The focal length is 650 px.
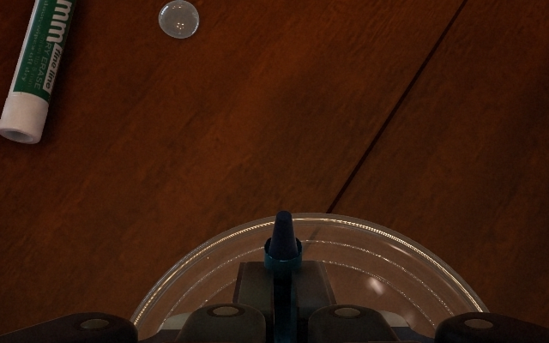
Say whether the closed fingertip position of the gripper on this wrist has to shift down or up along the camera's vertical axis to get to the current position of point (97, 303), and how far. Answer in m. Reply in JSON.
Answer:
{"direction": "down", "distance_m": 0.024}

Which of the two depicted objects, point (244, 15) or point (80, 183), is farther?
point (244, 15)

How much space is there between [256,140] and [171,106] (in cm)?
4.2

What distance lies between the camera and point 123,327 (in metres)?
0.09

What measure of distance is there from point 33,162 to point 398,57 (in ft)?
0.56

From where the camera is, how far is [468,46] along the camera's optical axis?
0.30 metres

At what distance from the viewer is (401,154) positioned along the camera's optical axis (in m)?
0.28

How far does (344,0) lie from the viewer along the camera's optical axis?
1.015ft

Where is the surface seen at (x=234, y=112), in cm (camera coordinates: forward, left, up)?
(29.1, 1.8, 2.6)

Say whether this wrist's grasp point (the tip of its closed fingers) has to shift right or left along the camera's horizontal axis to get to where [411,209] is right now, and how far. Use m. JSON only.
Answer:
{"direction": "right", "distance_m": 0.056}

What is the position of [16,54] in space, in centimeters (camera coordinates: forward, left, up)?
(30.3, 12.0, 5.5)

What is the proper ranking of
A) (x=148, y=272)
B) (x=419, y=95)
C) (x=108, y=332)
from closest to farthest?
(x=108, y=332)
(x=148, y=272)
(x=419, y=95)

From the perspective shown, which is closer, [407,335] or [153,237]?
[407,335]

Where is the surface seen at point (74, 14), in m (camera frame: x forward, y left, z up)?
(0.310, 0.096, 0.075)

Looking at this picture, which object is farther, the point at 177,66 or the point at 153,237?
the point at 177,66

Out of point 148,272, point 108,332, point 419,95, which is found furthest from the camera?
point 419,95

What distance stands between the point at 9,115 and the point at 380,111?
0.16 metres

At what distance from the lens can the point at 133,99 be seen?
0.29 m

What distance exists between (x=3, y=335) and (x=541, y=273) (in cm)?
22.9

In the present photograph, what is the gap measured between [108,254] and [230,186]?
0.06 m

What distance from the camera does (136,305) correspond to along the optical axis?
0.26 meters

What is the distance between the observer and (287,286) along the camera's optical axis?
136mm

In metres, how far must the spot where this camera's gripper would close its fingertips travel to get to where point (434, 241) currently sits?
0.14

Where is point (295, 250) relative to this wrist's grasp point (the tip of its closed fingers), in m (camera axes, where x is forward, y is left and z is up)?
(-0.012, -0.002, 0.014)

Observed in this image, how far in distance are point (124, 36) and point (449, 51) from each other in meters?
0.15

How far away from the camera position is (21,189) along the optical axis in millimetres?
281

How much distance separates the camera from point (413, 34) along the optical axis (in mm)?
302
